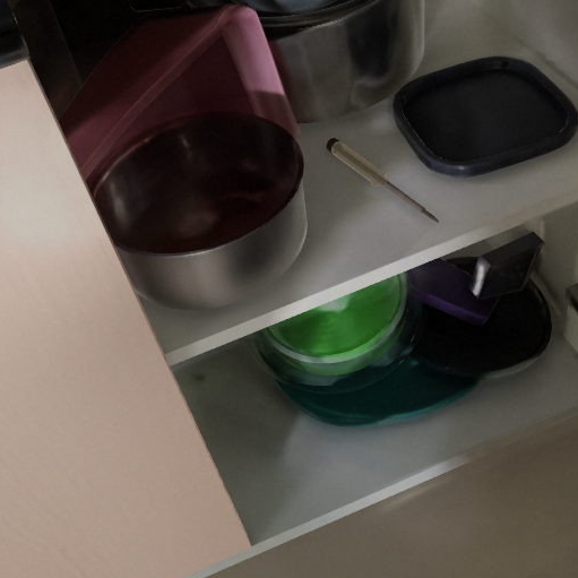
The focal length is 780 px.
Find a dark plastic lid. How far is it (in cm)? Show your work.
Position in the image: (436, 118)
Opposite edges: (406, 141), (560, 89)
Size in the image = √((560 − 406)² + (141 − 89)²) = 163 px
Actual size ≈ 13.9 cm
Depth = focal length × actual size / size in the image = 780 × 13.9 / 163 = 66.5 cm
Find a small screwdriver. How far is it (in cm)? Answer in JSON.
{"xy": [341, 153], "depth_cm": 64.9}
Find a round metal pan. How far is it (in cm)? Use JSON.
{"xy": [155, 201], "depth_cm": 65.4}
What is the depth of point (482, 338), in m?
0.86
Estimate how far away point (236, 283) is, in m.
0.55
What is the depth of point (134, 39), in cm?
63.0
